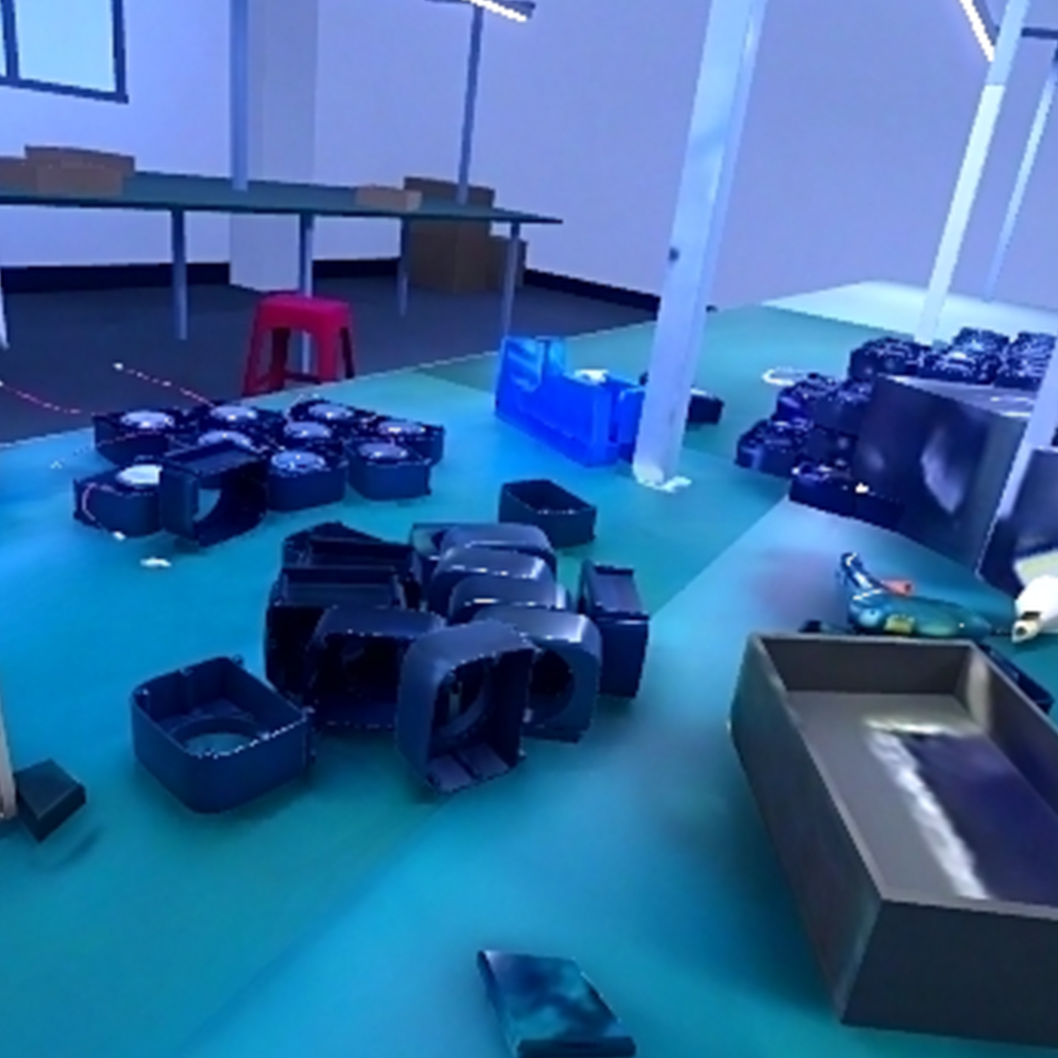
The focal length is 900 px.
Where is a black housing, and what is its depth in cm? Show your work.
Location: (240, 506)
Edges: (159, 492), (268, 492)
Span in pixels = 268 - 159 = 109 px
Actual span ≈ 8.8 cm
Depth = focal length × actual span / span in pixels = 900 × 8.8 / 109 = 72.7 cm
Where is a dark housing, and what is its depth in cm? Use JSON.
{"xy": [175, 698], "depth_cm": 47.6}
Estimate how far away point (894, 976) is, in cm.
35.9
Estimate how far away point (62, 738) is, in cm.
46.4
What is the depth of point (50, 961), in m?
0.345
